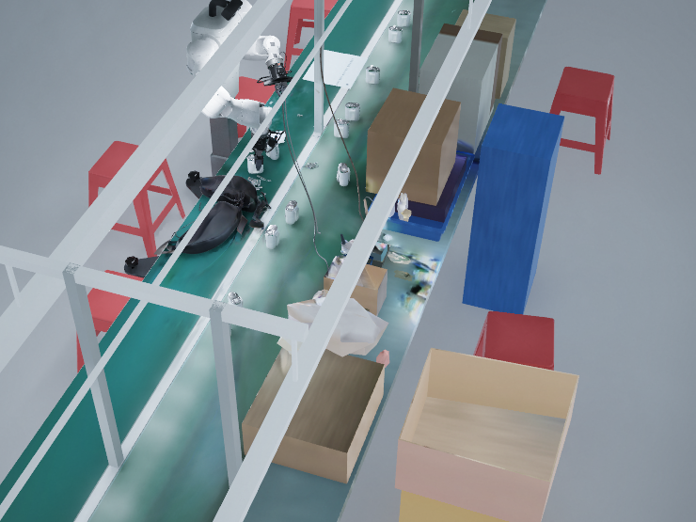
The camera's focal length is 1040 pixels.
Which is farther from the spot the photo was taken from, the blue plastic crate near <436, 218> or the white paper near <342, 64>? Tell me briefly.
That would be the white paper.
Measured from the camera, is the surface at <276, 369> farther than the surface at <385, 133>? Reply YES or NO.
NO
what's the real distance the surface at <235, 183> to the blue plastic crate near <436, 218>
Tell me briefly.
I get 0.88 metres.
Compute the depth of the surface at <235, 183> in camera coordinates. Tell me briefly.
About 4.47 metres.
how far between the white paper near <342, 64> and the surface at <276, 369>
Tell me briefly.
~2.22 metres
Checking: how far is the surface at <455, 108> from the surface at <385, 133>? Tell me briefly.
Best guess: 0.35 metres.
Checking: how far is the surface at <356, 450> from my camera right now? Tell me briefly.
Roughly 3.47 metres from the viewpoint.
